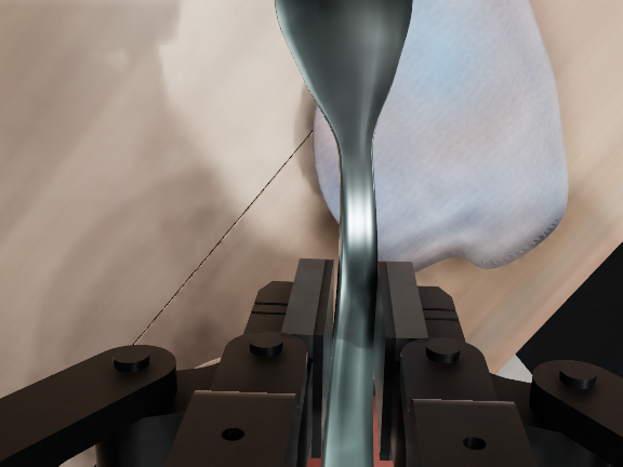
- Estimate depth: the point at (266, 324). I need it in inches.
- 5.4 inches
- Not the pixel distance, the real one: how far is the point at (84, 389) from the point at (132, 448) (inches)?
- 0.4 inches
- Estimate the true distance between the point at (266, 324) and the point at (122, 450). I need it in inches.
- 1.4 inches
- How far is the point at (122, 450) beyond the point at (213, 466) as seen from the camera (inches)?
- 1.1 inches
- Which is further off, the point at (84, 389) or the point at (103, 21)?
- the point at (103, 21)
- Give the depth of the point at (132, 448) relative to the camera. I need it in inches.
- 4.3 inches
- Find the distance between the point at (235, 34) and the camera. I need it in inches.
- 9.7 inches
